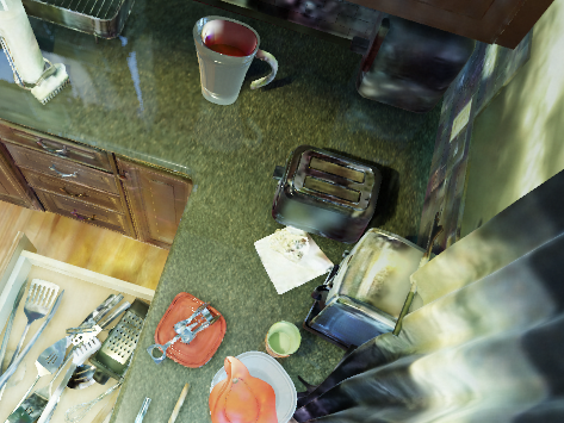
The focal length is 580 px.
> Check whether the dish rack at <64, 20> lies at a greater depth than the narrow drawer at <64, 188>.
No.
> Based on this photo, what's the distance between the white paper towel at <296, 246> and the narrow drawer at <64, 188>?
0.98 m.
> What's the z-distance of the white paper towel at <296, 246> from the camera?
1.52 m.
